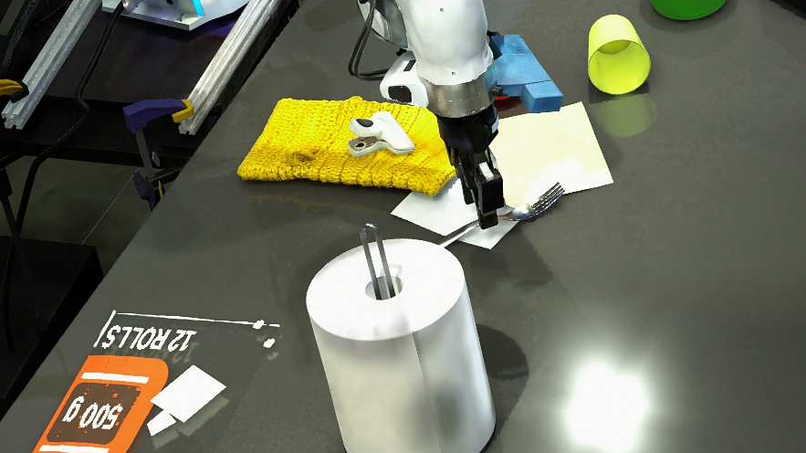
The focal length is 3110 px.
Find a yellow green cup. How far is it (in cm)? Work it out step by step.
Pixel: (619, 73)
Edge pixels: (619, 15), (619, 94)
Span in the image = 94 - 15 = 79 px
Actual span ≈ 10.0 cm
Depth = focal length · actual span / span in the image = 3110 · 10.0 / 79 = 393.7 cm
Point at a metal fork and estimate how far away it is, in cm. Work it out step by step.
Pixel: (538, 209)
Edge pixels: (509, 220), (563, 189)
Span in the image = √((563 - 509)² + (220 - 189)²) = 62 px
Actual span ≈ 7.2 cm
Depth = focal length · actual span / span in the image = 3110 · 7.2 / 62 = 361.2 cm
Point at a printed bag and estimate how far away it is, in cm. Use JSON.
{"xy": [132, 425], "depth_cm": 352.4}
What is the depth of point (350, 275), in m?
3.324
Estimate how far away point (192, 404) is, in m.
3.526
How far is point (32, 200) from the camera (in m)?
5.414
